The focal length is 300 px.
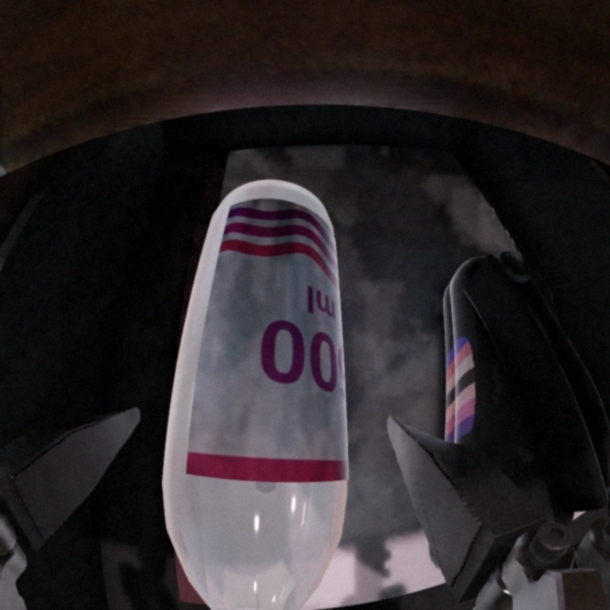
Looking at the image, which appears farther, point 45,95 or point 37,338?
point 37,338

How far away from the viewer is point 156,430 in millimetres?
134

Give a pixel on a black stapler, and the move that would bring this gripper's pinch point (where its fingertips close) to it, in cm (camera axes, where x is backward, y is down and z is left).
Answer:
[533,369], offset (0.4, -1.3, -10.1)

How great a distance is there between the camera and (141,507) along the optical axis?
0.112 meters

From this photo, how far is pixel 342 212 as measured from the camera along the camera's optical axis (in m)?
0.202

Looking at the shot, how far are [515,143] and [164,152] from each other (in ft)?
1.034

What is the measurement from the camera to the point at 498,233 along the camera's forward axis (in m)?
0.197

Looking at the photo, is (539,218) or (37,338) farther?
(539,218)

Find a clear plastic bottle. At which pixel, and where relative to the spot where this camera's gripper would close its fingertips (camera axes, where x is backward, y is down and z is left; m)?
(262, 531), offset (0.035, 0.018, -0.005)

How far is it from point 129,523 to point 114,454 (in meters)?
0.080

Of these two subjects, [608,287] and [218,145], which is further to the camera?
[218,145]

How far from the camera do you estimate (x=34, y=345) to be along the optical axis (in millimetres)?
90

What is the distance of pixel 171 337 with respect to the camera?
0.162m

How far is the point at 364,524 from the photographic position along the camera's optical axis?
0.345 ft

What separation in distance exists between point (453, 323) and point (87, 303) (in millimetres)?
188

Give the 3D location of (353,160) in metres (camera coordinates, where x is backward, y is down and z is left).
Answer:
(-0.238, -0.124, -0.041)

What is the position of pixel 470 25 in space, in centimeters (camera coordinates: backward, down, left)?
(-3.3, -5.2, -3.1)

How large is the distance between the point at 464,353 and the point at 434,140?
0.248 metres

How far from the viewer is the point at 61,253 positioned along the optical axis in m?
0.110
